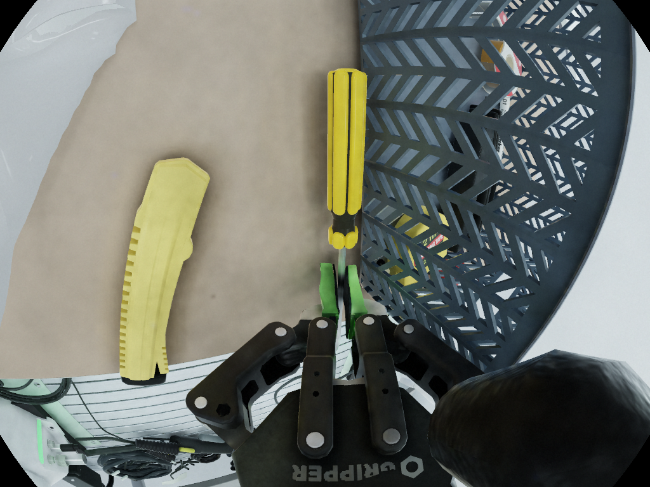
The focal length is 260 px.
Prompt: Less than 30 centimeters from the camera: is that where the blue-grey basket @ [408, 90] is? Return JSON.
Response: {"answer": true}

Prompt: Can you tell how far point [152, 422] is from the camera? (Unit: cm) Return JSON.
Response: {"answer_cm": 31.5}

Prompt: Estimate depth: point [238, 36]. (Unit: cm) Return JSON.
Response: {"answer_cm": 8.1}

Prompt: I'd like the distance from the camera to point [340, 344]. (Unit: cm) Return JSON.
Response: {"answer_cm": 49.5}

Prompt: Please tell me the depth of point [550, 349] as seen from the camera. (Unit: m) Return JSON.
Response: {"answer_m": 1.090}

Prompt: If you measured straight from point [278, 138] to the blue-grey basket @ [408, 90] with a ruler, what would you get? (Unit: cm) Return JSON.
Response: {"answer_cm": 9.2}

